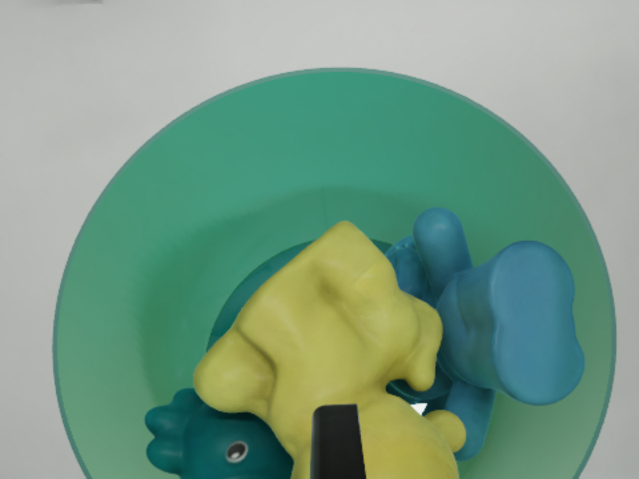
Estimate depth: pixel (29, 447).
Somewhere near 35.6 cm.

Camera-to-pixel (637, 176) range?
The depth is 37.3 cm.

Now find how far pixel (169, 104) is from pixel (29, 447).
Just about 13.5 cm.

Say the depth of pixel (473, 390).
Depth: 30.2 cm.

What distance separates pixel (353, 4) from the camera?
40.2 cm, roughly.

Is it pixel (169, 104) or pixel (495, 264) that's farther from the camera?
Pixel (169, 104) is the farther one.

